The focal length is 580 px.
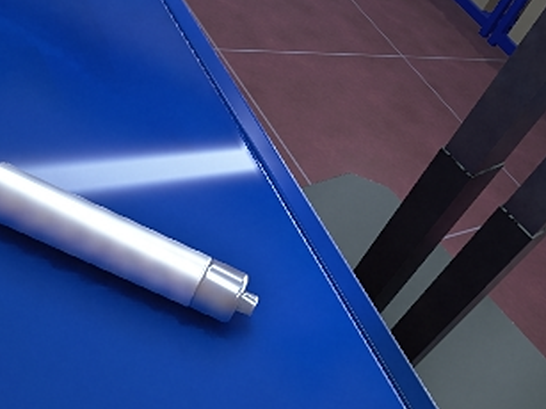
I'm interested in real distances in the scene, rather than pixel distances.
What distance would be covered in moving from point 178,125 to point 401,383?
103mm

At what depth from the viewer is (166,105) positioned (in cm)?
19.2

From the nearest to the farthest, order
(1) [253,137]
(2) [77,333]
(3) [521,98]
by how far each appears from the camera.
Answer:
(2) [77,333]
(1) [253,137]
(3) [521,98]

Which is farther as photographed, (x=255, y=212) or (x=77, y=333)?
(x=255, y=212)

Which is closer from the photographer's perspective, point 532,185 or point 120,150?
point 120,150

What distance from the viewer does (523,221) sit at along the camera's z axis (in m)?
0.588

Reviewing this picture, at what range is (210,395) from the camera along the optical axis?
0.130 metres

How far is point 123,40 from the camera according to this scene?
20.8 centimetres

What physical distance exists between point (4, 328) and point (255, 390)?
0.053 m

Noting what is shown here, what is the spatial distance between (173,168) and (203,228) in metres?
0.023

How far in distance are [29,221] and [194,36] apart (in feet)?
0.387

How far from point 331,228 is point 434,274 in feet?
0.683

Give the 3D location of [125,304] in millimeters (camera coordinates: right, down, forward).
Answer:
(-33, 23, 138)

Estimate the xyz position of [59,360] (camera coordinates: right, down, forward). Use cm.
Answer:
(-4.2, 3.2, 12.5)

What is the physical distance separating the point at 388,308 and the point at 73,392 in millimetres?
851

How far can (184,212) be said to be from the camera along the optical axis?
0.536ft

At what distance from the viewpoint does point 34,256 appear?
0.458 feet

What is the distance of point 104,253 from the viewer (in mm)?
135

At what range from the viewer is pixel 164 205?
163 millimetres

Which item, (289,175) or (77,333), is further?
(289,175)

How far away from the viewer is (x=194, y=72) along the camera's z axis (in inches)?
8.28

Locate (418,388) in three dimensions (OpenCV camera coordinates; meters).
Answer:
(0.039, 0.049, 0.150)

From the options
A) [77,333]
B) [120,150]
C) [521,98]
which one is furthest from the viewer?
[521,98]
